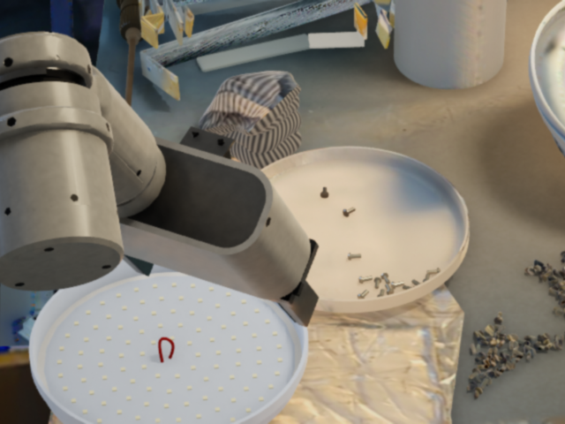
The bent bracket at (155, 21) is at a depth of 173 centimeters.
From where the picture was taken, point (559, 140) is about 163 centimeters away.
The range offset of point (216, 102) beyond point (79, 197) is 65 centimeters.
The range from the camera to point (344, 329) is 156 centimeters.
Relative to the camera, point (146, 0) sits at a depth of 179 centimeters.
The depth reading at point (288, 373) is 151 centimeters.
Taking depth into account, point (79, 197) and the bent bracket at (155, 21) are 69 centimeters apart.
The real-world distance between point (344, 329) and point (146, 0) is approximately 36 centimeters.
